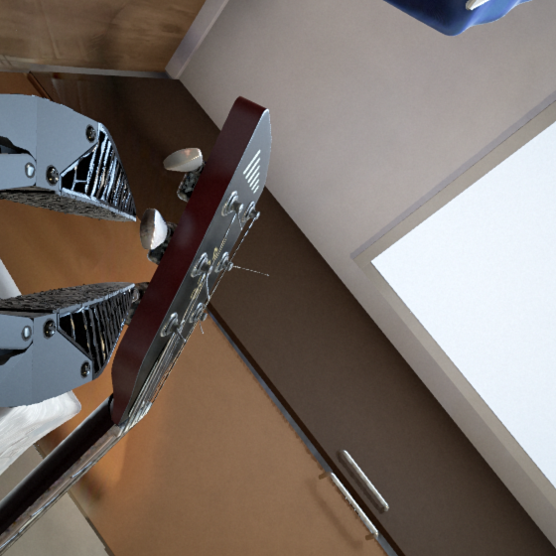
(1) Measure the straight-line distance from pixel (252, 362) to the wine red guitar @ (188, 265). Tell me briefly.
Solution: Straight line: 85.2 centimetres.
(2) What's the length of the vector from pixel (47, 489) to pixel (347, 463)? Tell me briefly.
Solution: It comes to 90.4 centimetres.
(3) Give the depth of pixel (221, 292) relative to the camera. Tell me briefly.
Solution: Roughly 110.1 centimetres from the viewpoint.
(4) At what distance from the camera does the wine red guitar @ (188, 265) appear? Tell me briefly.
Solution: 22.6 centimetres or so.
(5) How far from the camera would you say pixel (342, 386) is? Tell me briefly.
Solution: That's 119.7 centimetres.
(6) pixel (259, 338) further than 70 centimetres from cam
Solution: Yes
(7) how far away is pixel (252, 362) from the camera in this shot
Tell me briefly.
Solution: Approximately 105.5 centimetres.
